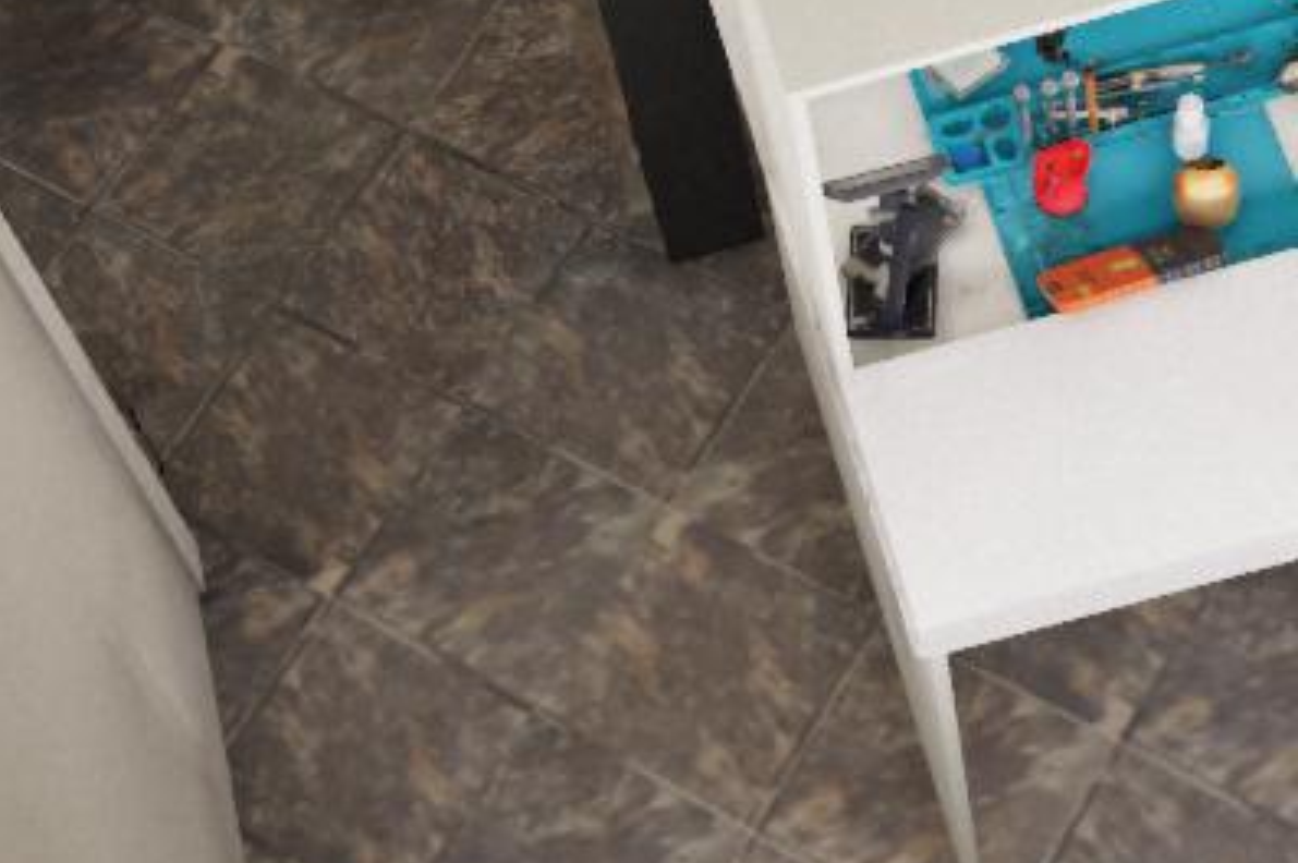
Determine the physical width of the gold rounded container. Answer in feet.

I'd put it at 0.2 feet.

